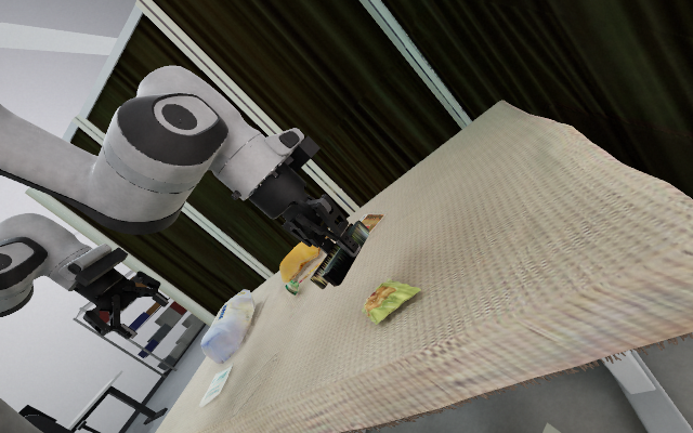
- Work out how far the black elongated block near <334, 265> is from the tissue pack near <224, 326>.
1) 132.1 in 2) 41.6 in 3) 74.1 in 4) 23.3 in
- 4
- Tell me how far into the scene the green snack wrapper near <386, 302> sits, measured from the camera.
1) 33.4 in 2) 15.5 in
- 2
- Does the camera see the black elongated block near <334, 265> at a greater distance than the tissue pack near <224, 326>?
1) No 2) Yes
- 1
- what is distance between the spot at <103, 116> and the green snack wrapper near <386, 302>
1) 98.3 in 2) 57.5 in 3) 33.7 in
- 2
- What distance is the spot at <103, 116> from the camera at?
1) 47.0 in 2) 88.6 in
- 1
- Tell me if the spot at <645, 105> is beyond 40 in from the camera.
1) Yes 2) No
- 2
